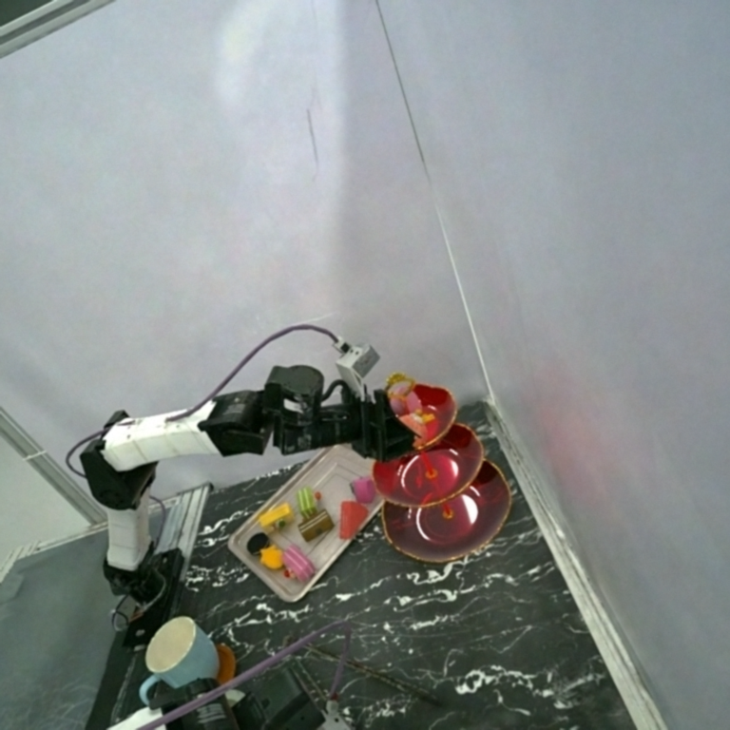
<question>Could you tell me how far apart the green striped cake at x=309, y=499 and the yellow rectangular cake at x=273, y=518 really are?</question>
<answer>8.4 centimetres.</answer>
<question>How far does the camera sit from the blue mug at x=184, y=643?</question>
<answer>81.6 centimetres.</answer>
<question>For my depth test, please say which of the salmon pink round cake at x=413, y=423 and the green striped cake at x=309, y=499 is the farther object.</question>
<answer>The green striped cake.</answer>
